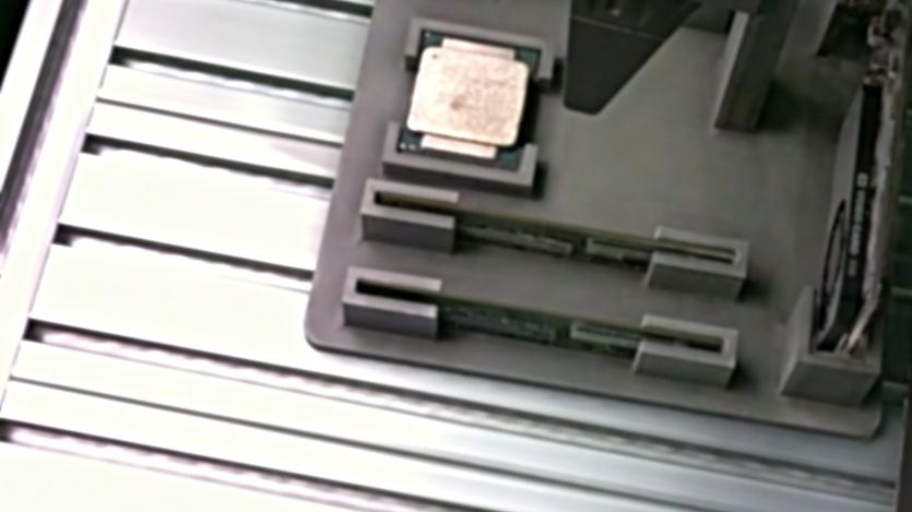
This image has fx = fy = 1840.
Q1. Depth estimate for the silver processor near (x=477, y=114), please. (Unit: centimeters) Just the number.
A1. 71.3

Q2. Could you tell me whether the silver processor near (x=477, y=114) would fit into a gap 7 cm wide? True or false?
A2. true

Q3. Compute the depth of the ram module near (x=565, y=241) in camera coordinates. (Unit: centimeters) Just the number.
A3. 69.3

